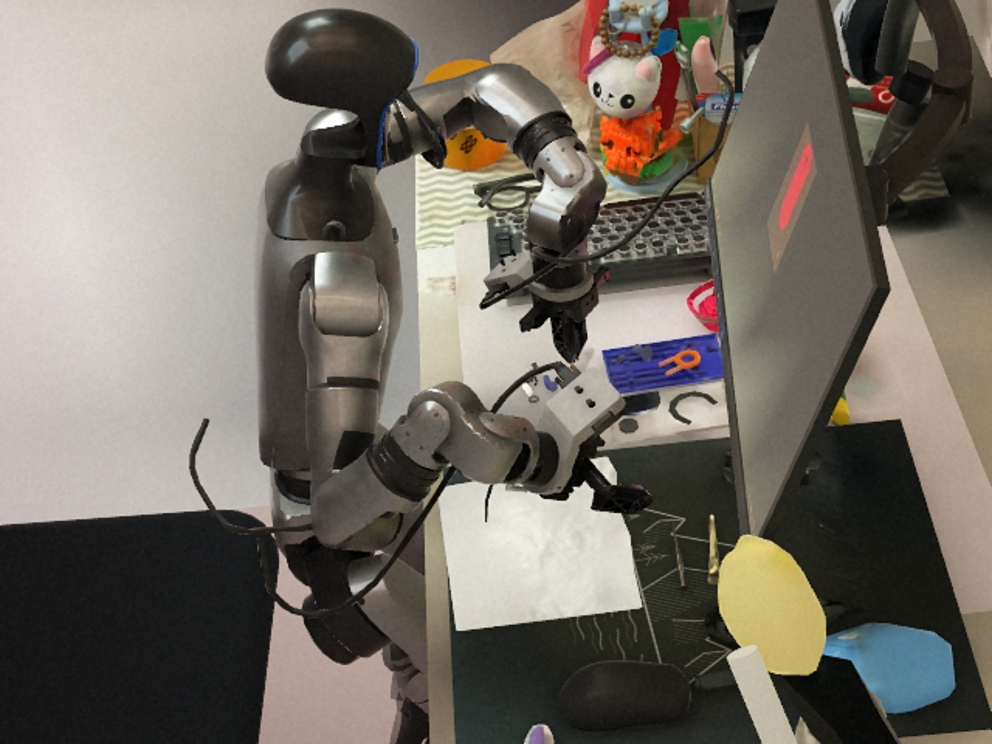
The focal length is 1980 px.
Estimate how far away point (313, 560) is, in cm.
211.4
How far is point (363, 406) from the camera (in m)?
1.80
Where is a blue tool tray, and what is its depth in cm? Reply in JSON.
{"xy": [710, 369], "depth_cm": 217.5}
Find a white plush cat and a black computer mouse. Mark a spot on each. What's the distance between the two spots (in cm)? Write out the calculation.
White plush cat: at (628, 76), depth ≈ 231.7 cm
Black computer mouse: at (639, 699), depth ≈ 179.9 cm
Difference in the image plane ≈ 64.4 cm
Depth difference = 231.7 - 179.9 = 51.8 cm
Distance = sqrt(difference in the image plane^2 + depth difference^2) = sqrt(64.4^2 + 51.8^2) = 82.6 cm
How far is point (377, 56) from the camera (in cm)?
179.5
